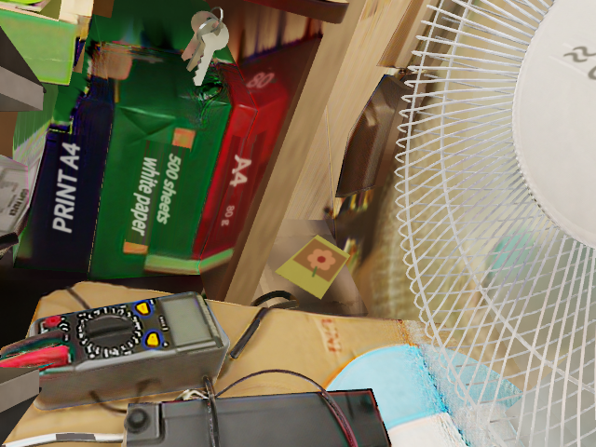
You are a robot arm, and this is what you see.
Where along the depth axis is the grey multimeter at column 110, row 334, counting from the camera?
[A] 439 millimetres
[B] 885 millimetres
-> [A]
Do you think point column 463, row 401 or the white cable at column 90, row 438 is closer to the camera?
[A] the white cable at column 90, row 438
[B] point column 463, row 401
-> [A]
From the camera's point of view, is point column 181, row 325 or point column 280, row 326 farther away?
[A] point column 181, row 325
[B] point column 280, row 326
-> [B]
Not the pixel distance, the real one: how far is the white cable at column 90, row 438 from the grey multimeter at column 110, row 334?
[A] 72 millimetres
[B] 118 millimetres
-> [A]
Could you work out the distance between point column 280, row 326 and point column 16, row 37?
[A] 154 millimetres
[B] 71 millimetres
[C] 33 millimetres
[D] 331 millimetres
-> [D]
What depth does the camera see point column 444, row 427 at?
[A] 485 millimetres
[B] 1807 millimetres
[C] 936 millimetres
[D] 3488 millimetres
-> [A]
